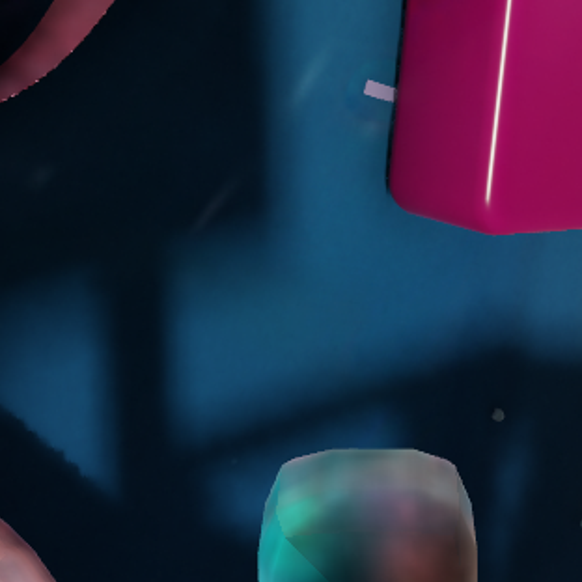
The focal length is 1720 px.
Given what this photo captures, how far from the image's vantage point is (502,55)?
33.3cm

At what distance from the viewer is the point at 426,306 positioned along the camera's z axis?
380mm

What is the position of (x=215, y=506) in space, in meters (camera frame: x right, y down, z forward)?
(-0.015, 0.042, 0.349)

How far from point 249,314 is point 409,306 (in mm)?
47

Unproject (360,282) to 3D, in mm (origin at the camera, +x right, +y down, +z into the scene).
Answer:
(15, -2, 364)

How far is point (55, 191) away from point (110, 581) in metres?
0.08

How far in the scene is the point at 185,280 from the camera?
13.01 inches

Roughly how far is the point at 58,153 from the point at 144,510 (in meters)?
0.07

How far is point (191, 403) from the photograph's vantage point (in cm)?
33.9

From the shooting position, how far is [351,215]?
35.7 centimetres

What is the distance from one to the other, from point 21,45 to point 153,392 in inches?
2.93

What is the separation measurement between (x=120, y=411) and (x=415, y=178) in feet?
0.25

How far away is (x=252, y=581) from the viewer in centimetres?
36.2

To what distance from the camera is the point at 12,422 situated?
31.1 cm

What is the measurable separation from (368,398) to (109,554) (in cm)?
7.0

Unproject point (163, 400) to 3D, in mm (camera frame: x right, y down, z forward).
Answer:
(-24, 21, 334)

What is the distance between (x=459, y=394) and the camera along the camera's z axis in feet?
1.29

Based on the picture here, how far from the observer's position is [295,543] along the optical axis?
11.1 centimetres
